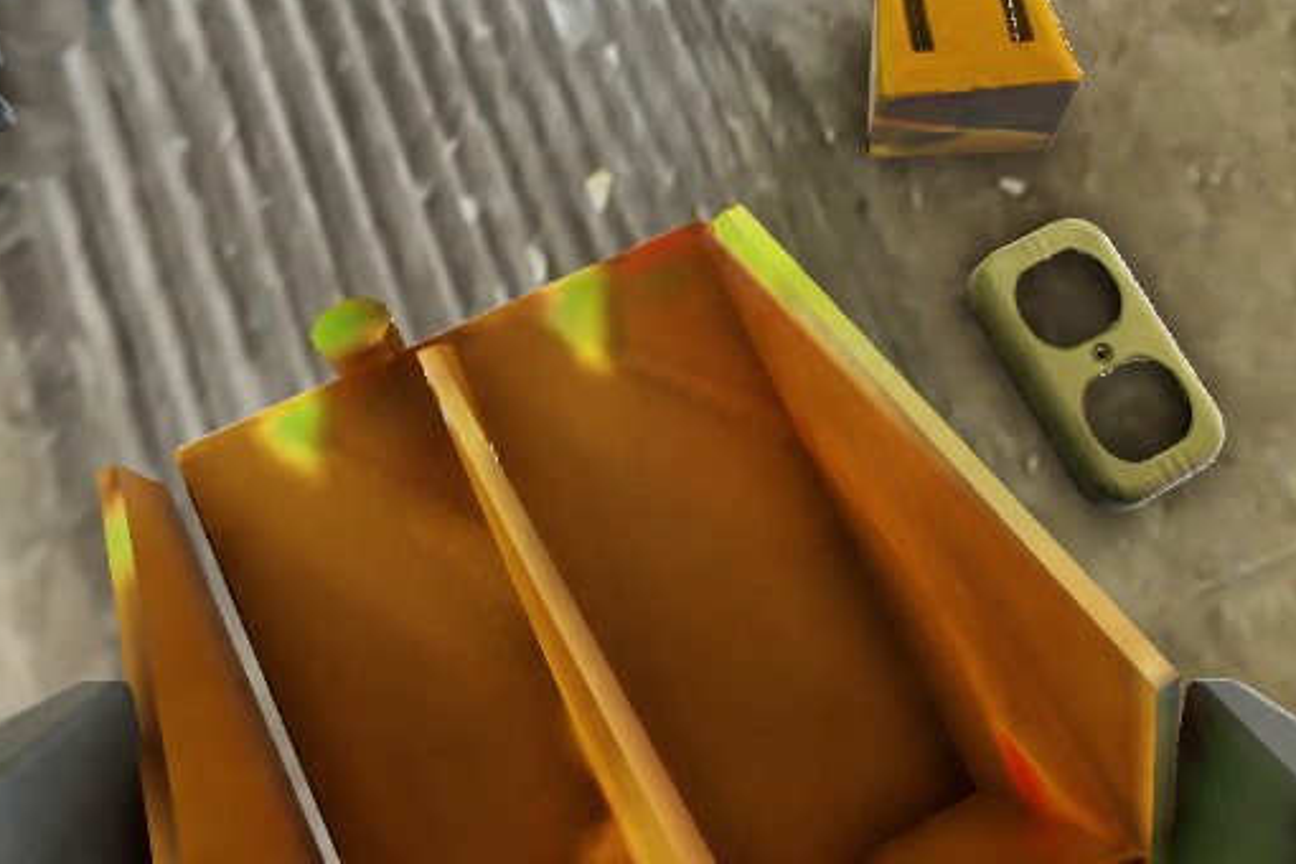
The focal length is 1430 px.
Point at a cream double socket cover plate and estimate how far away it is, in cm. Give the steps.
Position in the image: (1038, 364)
Endpoints: (1019, 240), (1170, 487)
Size in the image = √((1170 - 1019)² + (487 - 240)²) = 289 px
True size ≈ 8.5 cm
Distance from the camera = focal length · true size / size in the image = 1430 · 8.5 / 289 = 42.1 cm
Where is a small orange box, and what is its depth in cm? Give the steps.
Position in the image: (964, 72)
Endpoints: (872, 55), (1074, 55)
Size in the image = 1074 - 872 = 202 px
True size ≈ 5.8 cm
Distance from the camera = focal length · true size / size in the image = 1430 · 5.8 / 202 = 41.1 cm
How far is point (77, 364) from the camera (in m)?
0.298
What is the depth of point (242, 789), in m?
0.103
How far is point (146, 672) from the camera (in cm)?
9.3
